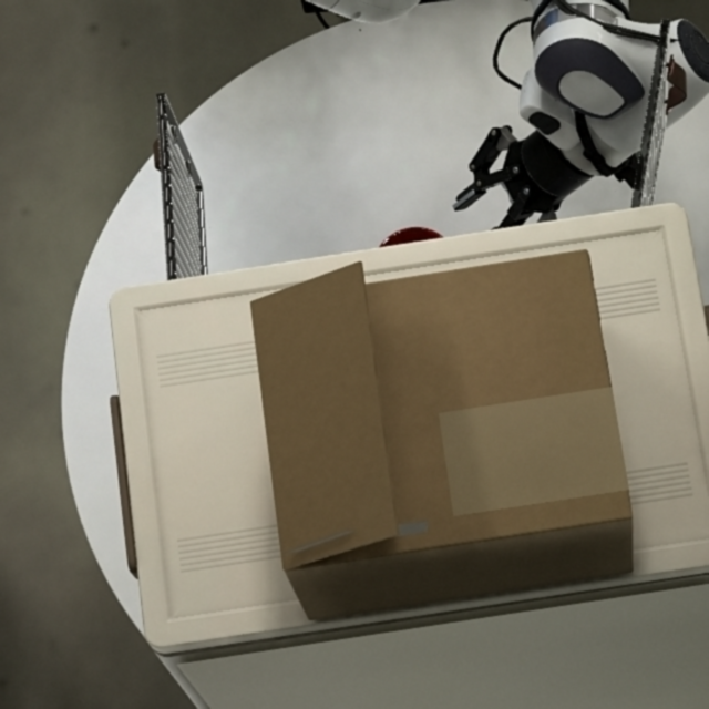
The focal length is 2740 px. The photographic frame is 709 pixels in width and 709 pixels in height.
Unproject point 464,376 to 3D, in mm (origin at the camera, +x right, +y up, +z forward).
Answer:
(80, -16, 1994)

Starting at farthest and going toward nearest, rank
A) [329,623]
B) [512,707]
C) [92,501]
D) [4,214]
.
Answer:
[4,214] → [92,501] → [512,707] → [329,623]

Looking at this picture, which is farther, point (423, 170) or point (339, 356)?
point (423, 170)

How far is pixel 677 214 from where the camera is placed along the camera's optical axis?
7.154 feet

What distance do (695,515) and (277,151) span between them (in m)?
1.142

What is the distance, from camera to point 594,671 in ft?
7.756

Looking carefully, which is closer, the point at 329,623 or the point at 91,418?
the point at 329,623

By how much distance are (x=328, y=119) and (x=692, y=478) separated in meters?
1.126

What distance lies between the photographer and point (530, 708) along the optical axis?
2.480m

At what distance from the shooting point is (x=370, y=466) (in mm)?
1925

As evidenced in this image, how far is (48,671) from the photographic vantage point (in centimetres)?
372.7

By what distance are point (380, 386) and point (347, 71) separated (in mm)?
1211

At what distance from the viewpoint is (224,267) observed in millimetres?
3094

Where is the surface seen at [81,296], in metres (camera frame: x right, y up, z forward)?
(-0.309, 0.066, 3.100)

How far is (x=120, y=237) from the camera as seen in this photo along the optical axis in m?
3.119

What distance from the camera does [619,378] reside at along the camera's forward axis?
2.146 meters

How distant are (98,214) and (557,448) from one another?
2.046m

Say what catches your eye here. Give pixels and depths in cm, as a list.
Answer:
- brown cardboard box [370,418]: 193.6 cm
